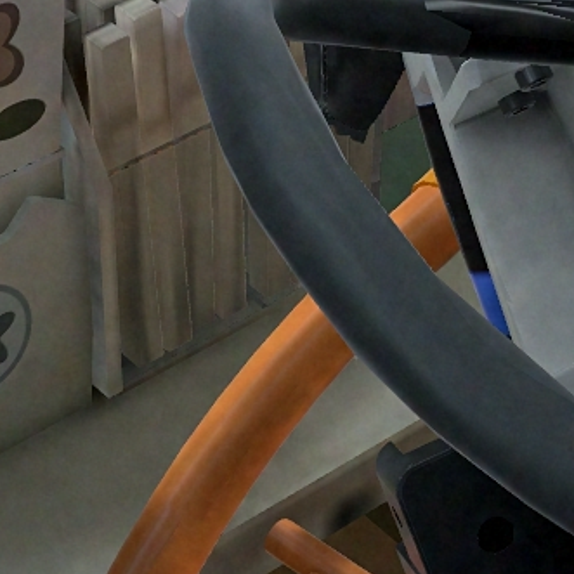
Depth of the spot at pixel column 32, row 382 from the viewer? Give it in cm. Just the number.
67.4

Going by depth from the camera, is the spot at pixel column 19, row 136 the nearer one relative to the spot at pixel column 533, row 51? Reply YES or NO.
NO.

Range to the spot at pixel column 16, row 571? Give it in cm. Just the number.
64.3

distance from camera to the spot at pixel column 493, row 510? Give it in cm. Just the number.
33.5

How far away from the viewer does the spot at pixel column 30, row 481 sit? Give it in cm. Just the number.
67.2

Depth reading at the spot at pixel column 158, row 371? Give it in cm. Just the number.
70.8

How much distance lies between the spot at pixel column 32, row 382 and the spot at pixel column 533, row 51, point to point? Give it in cm. Just the number.
40.3

